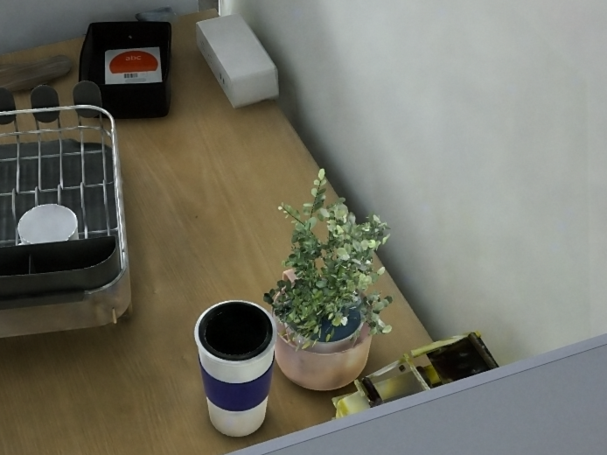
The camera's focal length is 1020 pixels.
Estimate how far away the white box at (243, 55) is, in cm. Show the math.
Real span ~ 9.4 cm
Edge pixels: (213, 74), (262, 45)
Apparent span = sqrt((262 - 213)**2 + (74 - 45)**2) = 57 px
Distance from the camera = focal length * real span / apparent span = 1020 * 9.4 / 57 = 168.2 cm
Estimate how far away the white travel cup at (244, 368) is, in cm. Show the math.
Real span ~ 8.0 cm
Edge pixels: (200, 368), (272, 368)
Apparent span = 272 - 200 = 72 px
Distance from the camera = focal length * real span / apparent span = 1020 * 8.0 / 72 = 113.3 cm
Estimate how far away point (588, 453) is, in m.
0.637
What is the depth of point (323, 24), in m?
1.447
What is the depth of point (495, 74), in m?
1.056
